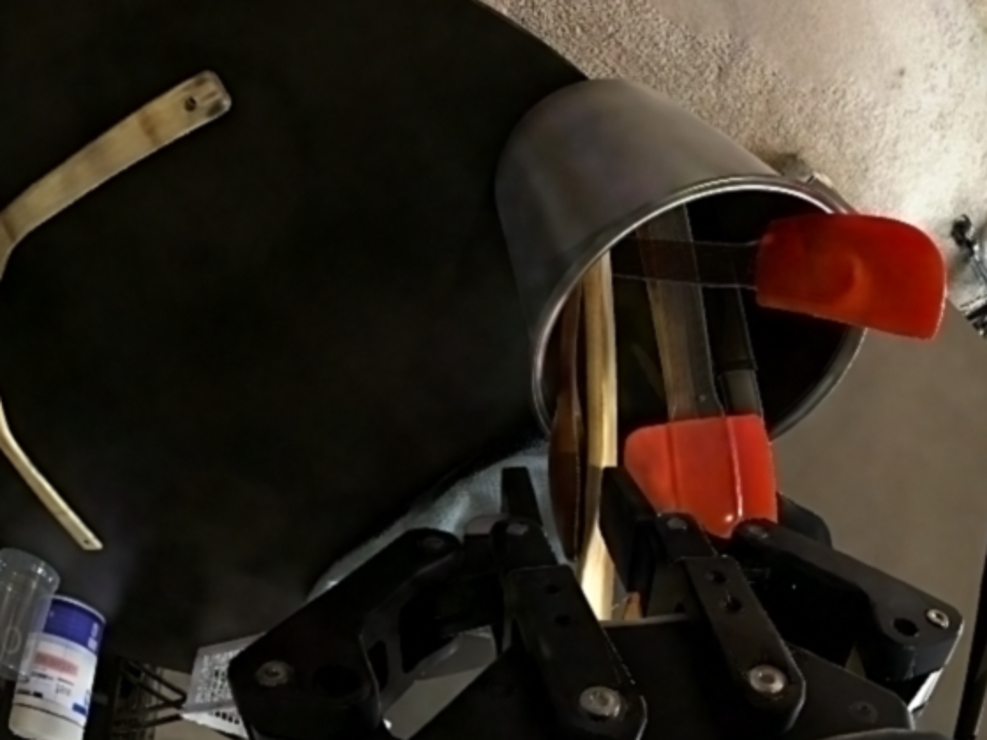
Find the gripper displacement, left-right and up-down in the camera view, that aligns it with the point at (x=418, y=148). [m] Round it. 0.06 metres left, 0.13 metres up
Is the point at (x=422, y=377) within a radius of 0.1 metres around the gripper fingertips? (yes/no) no
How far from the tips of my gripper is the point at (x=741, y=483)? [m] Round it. approx. 0.09 metres
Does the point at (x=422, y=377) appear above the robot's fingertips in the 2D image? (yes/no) yes
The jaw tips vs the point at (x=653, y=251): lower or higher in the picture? lower
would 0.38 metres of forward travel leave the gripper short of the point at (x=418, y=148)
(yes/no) no
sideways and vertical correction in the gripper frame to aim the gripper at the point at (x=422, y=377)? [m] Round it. 0.06 metres left, 0.02 metres down
